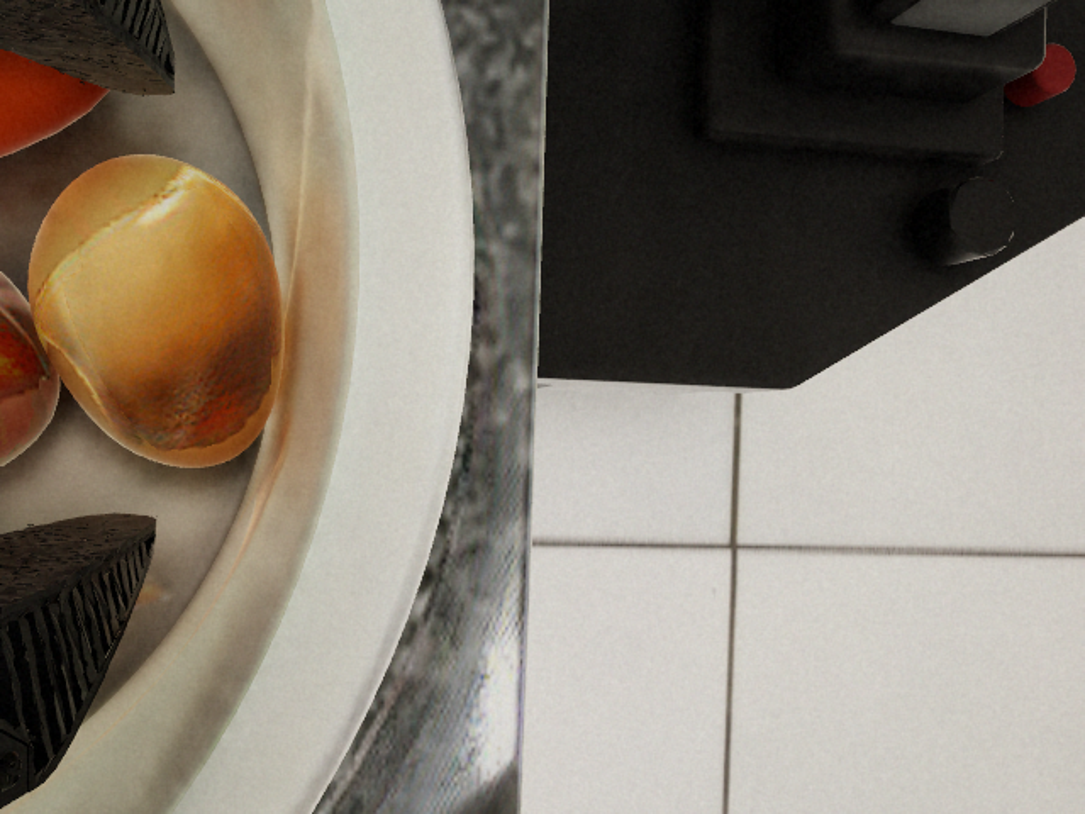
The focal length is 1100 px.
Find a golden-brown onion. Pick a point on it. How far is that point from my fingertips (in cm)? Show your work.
Where the fingertips would meet: pixel (164, 309), depth ~ 19.7 cm
Golden-brown onion: pixel (192, 297), depth ~ 17.6 cm
Forward = object depth - fingertip depth = 17.6 - 19.7 = -2.1 cm
Right of the fingertips ~ 1.2 cm
Down from the fingertips ~ 0.0 cm
Distance = sqrt(forward**2 + right**2 + down**2) = sqrt((-2.1)**2 + 1.2**2 + 0.0**2) = 2.4 cm
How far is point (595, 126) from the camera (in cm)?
72.8
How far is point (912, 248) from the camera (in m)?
0.777
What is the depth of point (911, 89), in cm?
72.5
